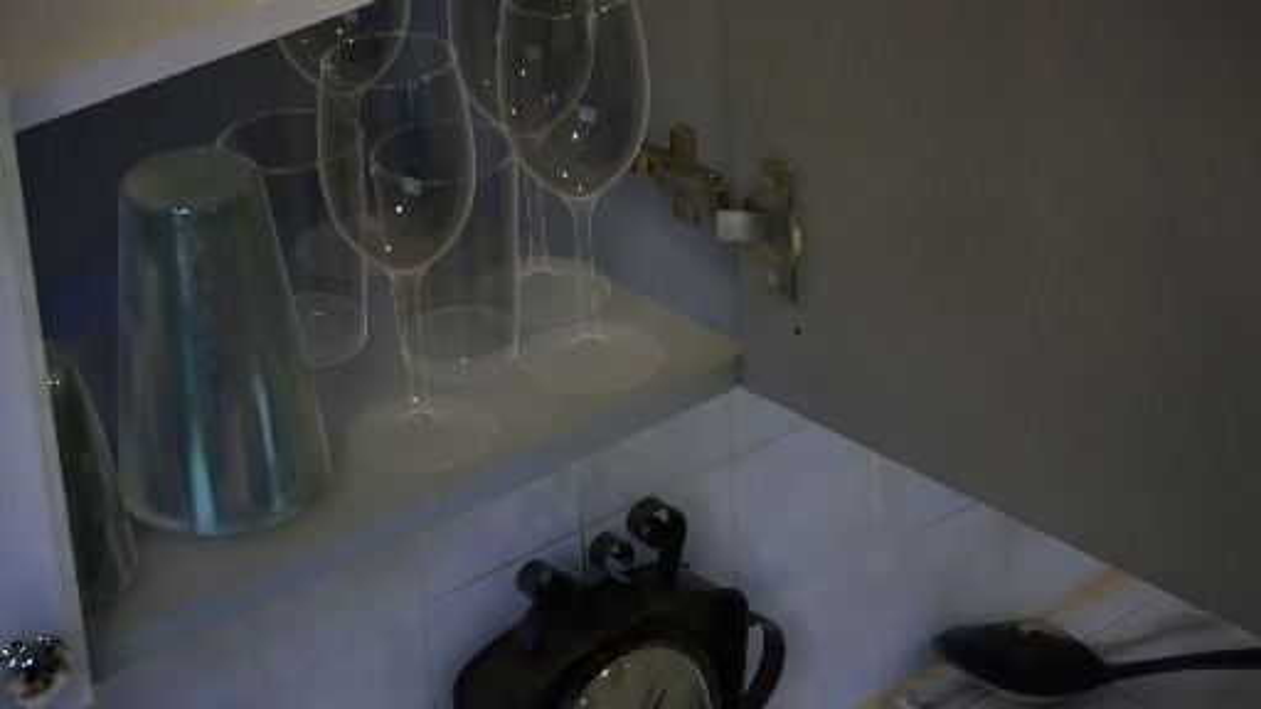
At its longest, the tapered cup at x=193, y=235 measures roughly 16 cm.
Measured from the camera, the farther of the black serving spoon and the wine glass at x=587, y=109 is the black serving spoon.
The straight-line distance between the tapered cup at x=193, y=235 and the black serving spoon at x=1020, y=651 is 95 cm.
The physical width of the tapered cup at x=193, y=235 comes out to 8 cm.
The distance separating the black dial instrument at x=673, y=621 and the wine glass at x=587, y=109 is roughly 57 cm.
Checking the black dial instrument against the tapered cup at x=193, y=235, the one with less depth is the tapered cup.
